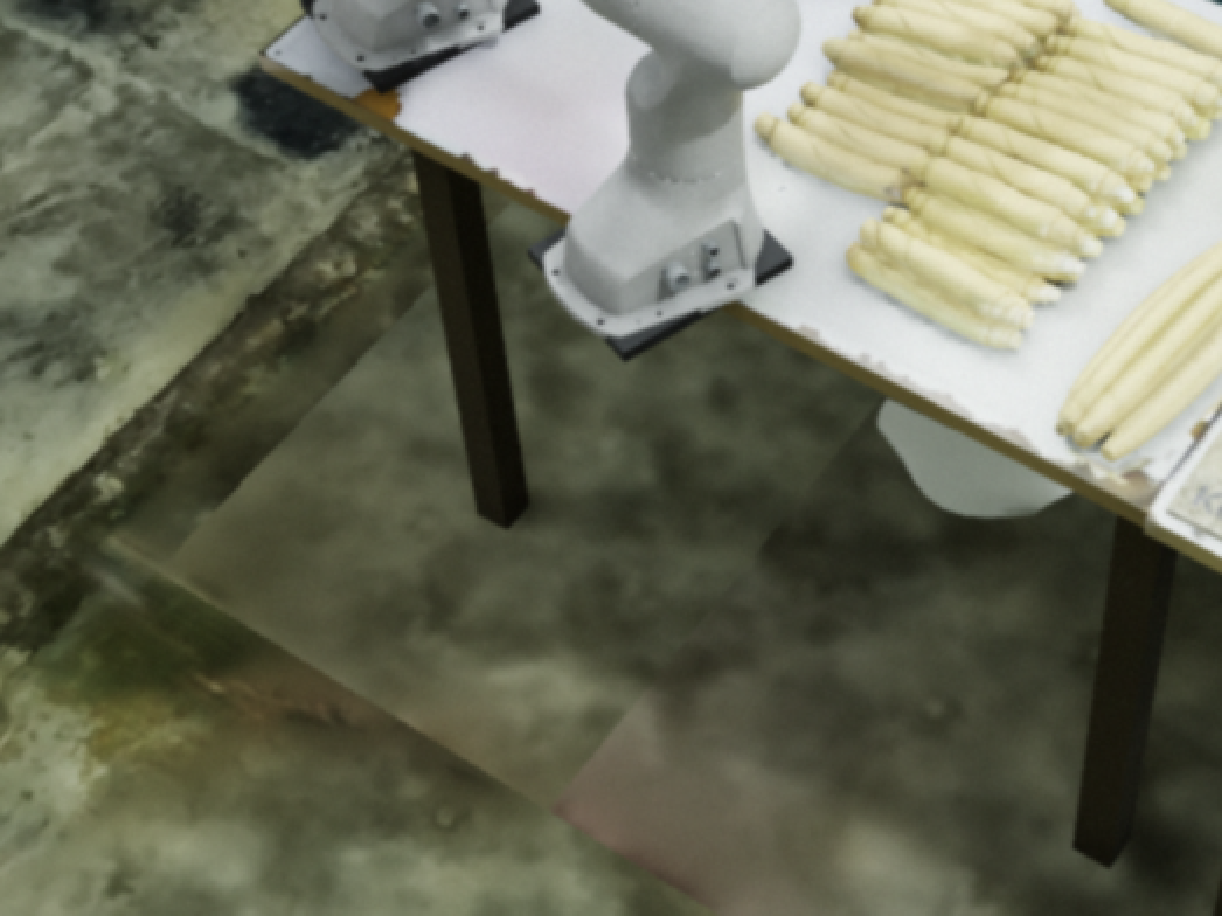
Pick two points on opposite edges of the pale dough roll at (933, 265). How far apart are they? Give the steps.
Actual span ≈ 18.7 cm
Opposite edges: (864, 222), (1022, 320)
Span in the image = √((1022 − 864)² + (320 − 222)²) = 186 px
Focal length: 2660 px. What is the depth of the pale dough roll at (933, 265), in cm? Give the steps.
Depth = focal length × actual span ÷ span in the image = 2660 × 18.7 ÷ 186 = 267.4 cm
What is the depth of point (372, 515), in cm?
355.1
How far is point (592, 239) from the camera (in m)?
2.562
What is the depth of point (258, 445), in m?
3.640
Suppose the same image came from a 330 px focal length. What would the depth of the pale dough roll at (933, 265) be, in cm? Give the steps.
Depth = focal length × actual span ÷ span in the image = 330 × 18.7 ÷ 186 = 33.2 cm
